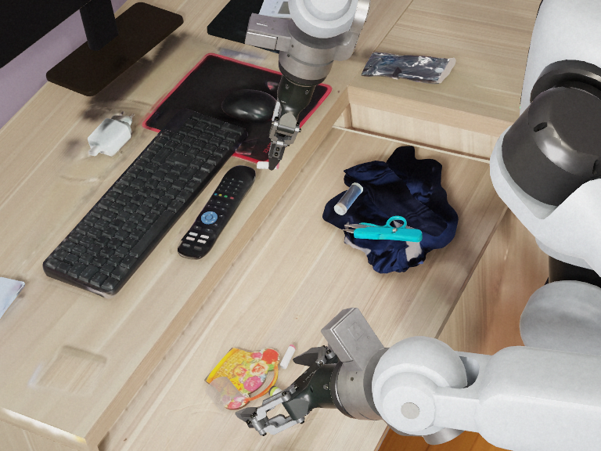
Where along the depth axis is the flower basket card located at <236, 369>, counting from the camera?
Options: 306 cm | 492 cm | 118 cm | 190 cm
190 cm
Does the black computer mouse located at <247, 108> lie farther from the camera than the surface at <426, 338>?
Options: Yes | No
Yes
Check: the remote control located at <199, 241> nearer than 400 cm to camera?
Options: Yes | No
Yes
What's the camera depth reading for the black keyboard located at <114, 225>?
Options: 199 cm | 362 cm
199 cm
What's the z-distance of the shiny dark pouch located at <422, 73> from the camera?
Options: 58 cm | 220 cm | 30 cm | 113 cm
220 cm
